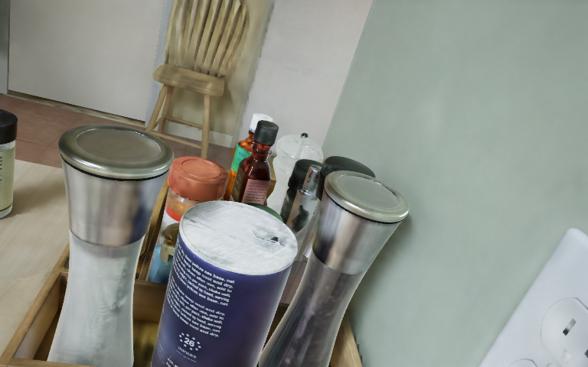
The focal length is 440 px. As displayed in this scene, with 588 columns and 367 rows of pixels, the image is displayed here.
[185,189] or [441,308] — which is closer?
[441,308]

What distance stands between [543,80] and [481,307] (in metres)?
0.13

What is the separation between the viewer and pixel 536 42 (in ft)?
0.84

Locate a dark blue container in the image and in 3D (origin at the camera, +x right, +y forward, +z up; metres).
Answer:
(233, 326), at (-0.041, 0.297, -0.097)

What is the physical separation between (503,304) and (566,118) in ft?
0.34

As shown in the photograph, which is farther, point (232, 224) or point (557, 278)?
point (232, 224)

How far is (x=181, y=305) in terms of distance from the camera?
30.1cm

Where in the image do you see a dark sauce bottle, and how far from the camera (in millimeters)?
(251, 188), 529 millimeters

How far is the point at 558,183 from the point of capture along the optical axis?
0.22m

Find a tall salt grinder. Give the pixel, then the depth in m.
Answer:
(94, 284), 0.284 m

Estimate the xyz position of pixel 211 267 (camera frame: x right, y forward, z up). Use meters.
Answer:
(-0.052, 0.277, -0.053)

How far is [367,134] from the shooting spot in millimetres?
484

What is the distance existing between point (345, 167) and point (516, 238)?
6.60 inches

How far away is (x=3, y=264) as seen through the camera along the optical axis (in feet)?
1.37

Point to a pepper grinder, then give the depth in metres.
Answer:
[312, 319], 0.345 metres

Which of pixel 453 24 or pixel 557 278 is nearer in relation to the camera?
pixel 557 278

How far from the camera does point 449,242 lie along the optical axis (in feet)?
0.98

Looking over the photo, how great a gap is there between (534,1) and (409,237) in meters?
0.18

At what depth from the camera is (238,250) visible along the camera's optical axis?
0.963ft

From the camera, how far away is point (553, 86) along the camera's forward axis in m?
0.24

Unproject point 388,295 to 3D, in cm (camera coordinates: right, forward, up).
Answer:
(7.8, 36.3, -9.3)
